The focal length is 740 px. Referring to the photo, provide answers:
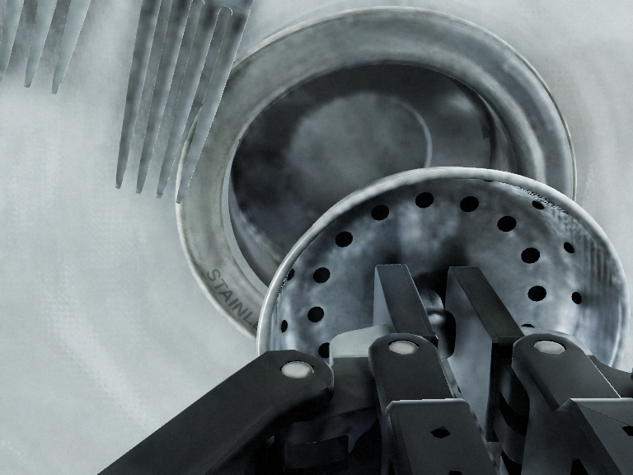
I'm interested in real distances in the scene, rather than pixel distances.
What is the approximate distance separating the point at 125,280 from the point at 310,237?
0.302ft

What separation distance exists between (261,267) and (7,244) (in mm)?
78

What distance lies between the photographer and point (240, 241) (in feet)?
0.774

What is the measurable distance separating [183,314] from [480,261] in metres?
0.097

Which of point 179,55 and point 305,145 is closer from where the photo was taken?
point 179,55

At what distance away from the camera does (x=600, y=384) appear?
0.373ft

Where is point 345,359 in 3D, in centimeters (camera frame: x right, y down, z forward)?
(0.5, 2.2, 13.1)

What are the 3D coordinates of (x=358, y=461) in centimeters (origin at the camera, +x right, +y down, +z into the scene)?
(0.7, 3.6, 12.1)

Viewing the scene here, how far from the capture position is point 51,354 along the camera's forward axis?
0.222 metres

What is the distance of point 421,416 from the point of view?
9.8 cm

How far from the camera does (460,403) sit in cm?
10.1

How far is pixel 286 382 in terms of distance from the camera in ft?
0.374

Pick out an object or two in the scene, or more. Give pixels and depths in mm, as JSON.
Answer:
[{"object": "small fork", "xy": [64, 51], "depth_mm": 171}, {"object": "large fork", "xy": [208, 114], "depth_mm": 184}]

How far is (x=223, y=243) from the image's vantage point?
22.1 cm

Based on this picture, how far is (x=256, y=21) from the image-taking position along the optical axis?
18.8 centimetres

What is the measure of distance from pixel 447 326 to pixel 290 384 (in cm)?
5.6

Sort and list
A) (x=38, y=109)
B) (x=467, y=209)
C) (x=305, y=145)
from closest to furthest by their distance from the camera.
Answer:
1. (x=467, y=209)
2. (x=38, y=109)
3. (x=305, y=145)

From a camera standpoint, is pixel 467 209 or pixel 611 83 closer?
pixel 467 209
